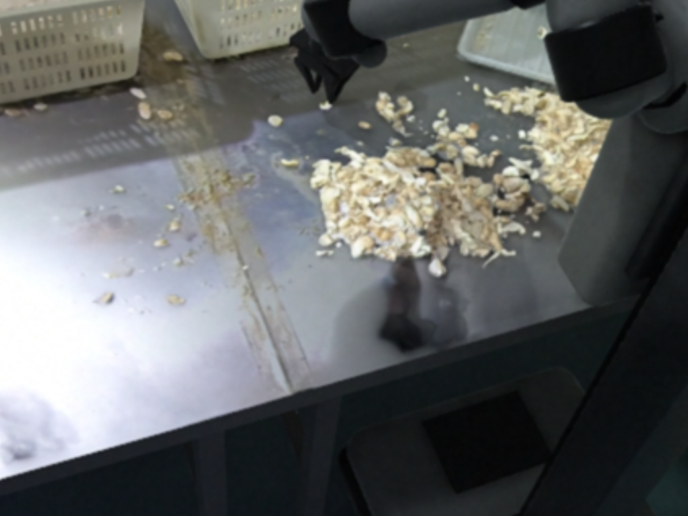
point (121, 399) further from lens than point (439, 406)
Write 1 for yes and 0 for no.
Answer:
0
How far apart are point (439, 406) and point (511, 72) in real space, point to point?
Answer:
2.0 ft
how about point (93, 254), is it farther than 6 ft from the camera
Write 1 for yes and 0 for no.
Answer:
0
